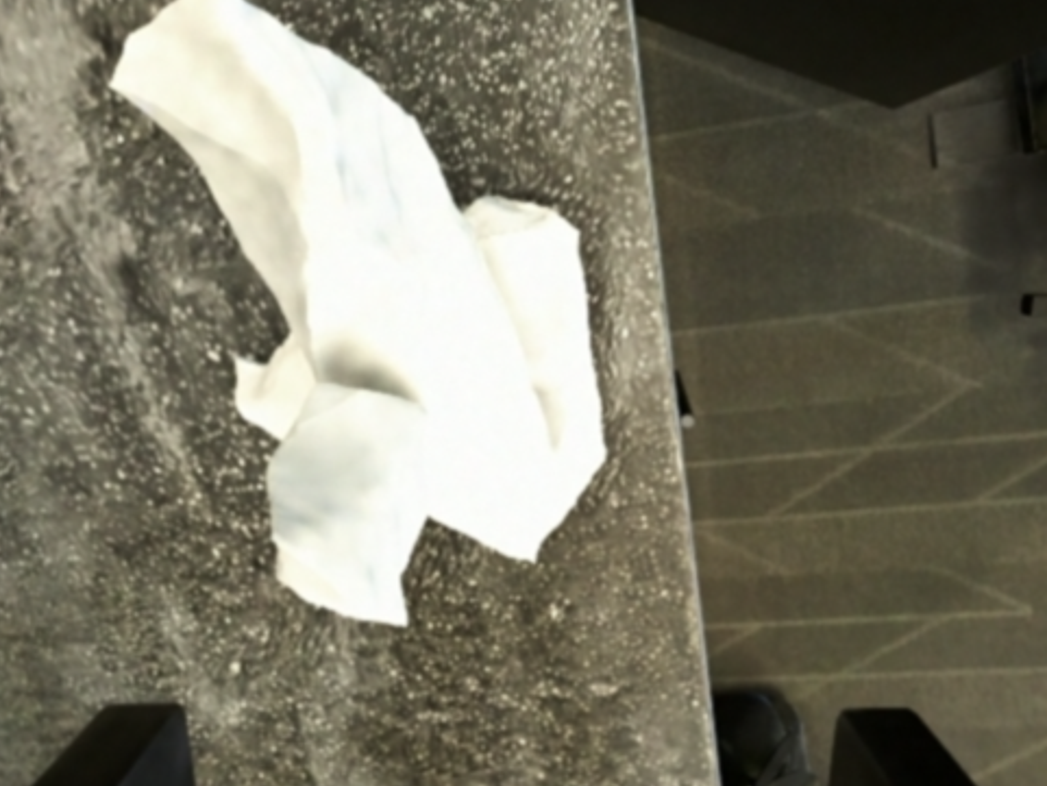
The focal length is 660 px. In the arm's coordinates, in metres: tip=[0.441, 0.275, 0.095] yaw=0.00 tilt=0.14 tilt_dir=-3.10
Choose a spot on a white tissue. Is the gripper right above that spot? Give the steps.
White tissue: at (390, 305)
Where the gripper would land: (592, 385)
Gap right in the image ≈ -0.043 m
Gap up in the image ≈ 0.036 m
Image right, in the arm's axes = (cos(yaw), sin(yaw)) = (cos(0.00), sin(0.00)) = (1.000, 0.000)
Image up, in the arm's axes = (-sin(yaw), cos(yaw)) = (0.000, 1.000)
Move = gap right × image right + gap up × image up = -0.043 × (1.000, 0.000) + 0.036 × (0.000, 1.000) = (-0.043, 0.036) m
Target = tip + move = (0.441, 0.275) + (-0.043, 0.036) = (0.398, 0.311) m
Length of the move = √((-0.043)² + 0.036²) = 0.056 m
Lined up (within 0.02 m)? 0.056 ≥ 0.02, so no
